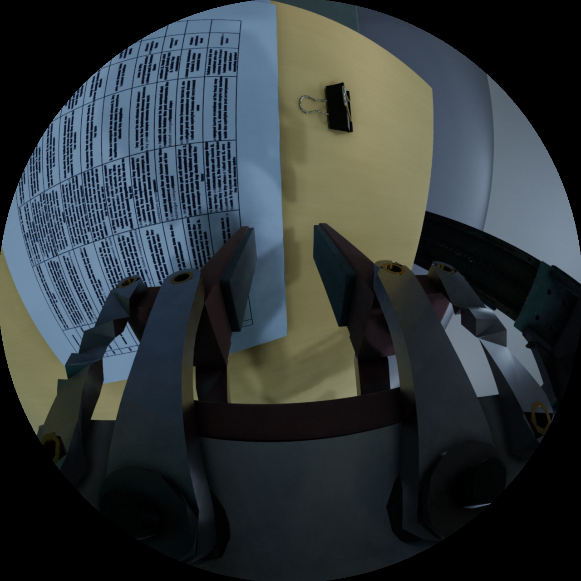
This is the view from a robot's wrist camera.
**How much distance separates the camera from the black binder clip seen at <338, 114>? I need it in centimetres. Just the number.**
10.9

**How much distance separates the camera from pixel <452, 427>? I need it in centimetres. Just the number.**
1.3

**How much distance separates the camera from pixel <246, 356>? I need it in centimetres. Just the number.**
20.0

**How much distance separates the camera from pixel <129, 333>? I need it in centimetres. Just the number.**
11.0

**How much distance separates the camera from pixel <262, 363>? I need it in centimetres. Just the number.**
21.5

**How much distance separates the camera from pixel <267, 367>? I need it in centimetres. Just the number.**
22.3

